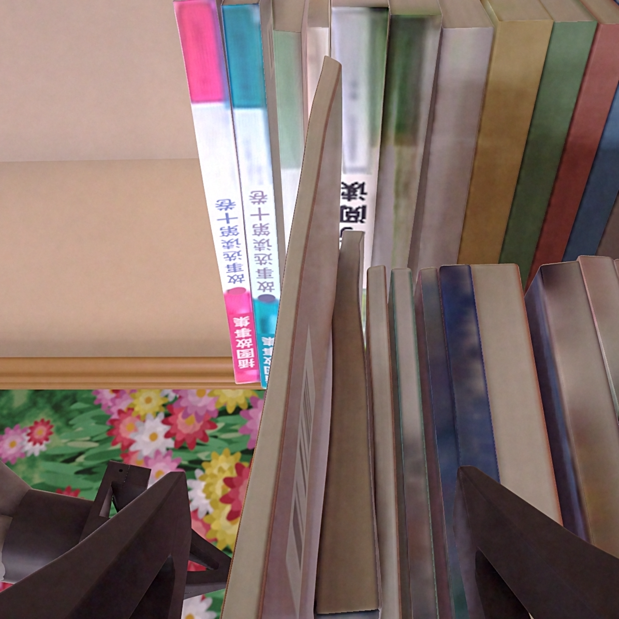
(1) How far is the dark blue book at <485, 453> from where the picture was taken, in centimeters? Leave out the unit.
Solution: 17.3
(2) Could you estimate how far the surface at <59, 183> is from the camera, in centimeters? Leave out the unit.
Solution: 121.0
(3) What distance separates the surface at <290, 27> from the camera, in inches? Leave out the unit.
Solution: 10.1
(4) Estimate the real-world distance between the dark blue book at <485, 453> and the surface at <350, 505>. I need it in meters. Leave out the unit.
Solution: 0.047
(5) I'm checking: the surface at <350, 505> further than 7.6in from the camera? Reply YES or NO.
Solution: NO
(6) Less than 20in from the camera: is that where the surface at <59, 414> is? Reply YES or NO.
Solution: NO
